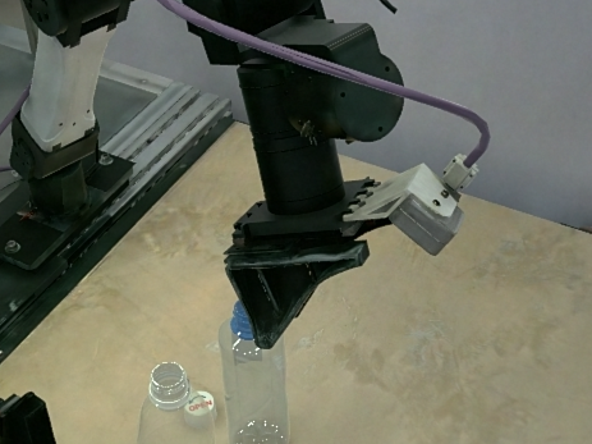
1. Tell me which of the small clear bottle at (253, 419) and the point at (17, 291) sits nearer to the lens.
small clear bottle at (253, 419)
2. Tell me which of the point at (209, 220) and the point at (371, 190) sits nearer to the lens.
point at (371, 190)
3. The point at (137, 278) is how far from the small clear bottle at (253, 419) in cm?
29.2
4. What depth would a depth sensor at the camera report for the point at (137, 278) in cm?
117.1
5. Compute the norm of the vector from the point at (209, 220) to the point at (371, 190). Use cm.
48.5
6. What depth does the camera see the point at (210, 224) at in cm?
123.4
